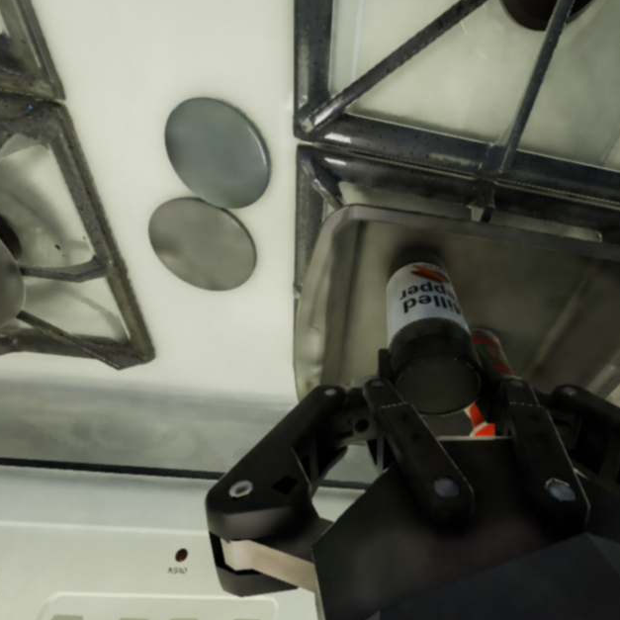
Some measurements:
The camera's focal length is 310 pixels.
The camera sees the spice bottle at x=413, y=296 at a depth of 15.7 centimeters.
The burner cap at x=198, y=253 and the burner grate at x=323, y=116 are 14.9 centimeters apart.
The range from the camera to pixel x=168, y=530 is 25.3 centimeters.
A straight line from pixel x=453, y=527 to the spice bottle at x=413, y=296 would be 11.7 centimeters long.
